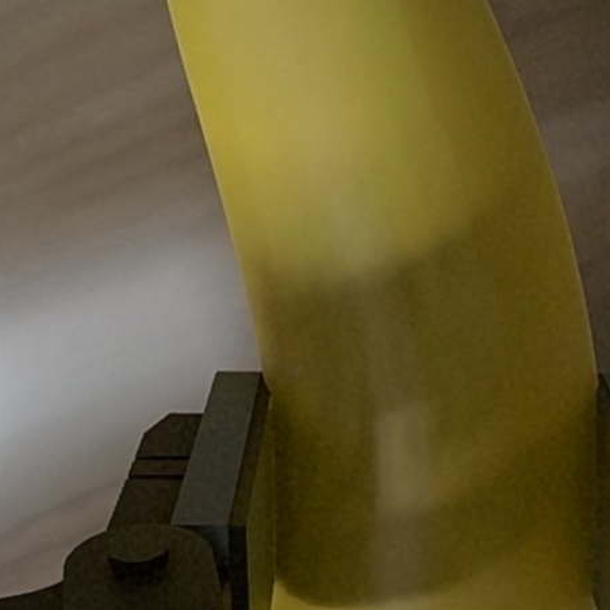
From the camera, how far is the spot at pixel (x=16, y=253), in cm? about 22.5 cm
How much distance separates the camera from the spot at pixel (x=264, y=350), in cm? about 13.2 cm
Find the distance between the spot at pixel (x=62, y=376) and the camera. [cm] about 23.0 cm
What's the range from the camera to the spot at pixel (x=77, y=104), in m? about 0.218 m
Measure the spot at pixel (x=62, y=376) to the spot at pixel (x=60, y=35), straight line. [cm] about 6.1 cm
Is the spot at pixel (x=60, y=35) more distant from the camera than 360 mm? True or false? false
